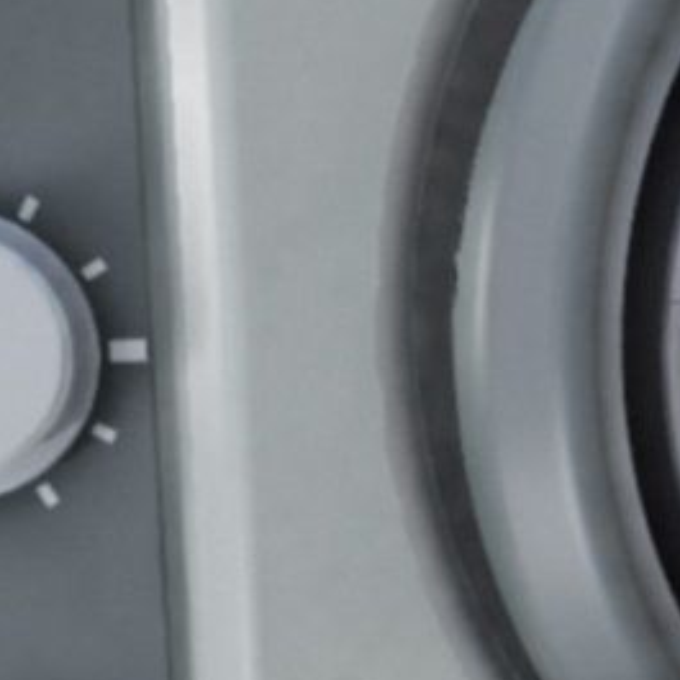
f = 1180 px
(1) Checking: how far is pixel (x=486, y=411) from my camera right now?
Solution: 7.7 inches or so.
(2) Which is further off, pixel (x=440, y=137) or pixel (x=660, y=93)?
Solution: That would be pixel (x=440, y=137).
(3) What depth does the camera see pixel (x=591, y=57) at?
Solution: 7.6 inches.
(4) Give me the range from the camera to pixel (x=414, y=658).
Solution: About 8.0 inches.
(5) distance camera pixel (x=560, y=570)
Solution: I'd say 7.5 inches.
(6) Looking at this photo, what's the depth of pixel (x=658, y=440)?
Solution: Roughly 8.3 inches from the viewpoint.
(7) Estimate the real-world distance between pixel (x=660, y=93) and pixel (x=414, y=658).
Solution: approx 4.1 inches
